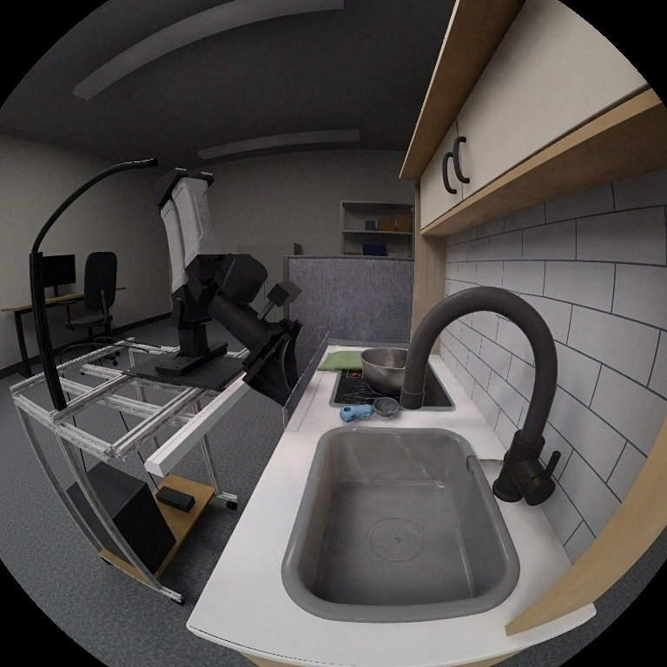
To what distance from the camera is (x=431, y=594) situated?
16.0 cm

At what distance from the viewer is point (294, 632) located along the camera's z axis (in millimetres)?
97

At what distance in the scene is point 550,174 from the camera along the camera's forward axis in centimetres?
13.6

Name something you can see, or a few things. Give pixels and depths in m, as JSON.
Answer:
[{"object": "green napkin", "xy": [355, 361], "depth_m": 0.559}, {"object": "black tap", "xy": [535, 486], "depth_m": 0.156}, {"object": "blue handled spoon", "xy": [387, 405], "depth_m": 0.391}]

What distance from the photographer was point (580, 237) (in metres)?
0.157

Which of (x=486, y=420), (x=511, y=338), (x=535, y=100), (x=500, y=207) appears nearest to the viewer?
(x=535, y=100)

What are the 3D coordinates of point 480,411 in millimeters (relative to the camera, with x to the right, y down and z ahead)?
(224, 118, 371)

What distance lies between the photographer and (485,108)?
0.185 meters

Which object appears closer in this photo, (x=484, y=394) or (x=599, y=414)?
(x=599, y=414)

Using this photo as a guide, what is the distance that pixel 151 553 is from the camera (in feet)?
1.498

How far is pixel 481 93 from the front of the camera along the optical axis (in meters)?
0.181

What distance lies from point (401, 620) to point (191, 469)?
122.5cm

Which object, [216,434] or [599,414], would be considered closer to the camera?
[599,414]

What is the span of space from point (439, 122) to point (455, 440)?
436mm

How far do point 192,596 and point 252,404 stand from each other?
126.4 cm

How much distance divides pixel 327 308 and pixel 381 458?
520 millimetres

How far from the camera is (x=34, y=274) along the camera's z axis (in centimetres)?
22.9

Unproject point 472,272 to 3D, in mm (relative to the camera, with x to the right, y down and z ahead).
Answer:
(241, -106, 429)
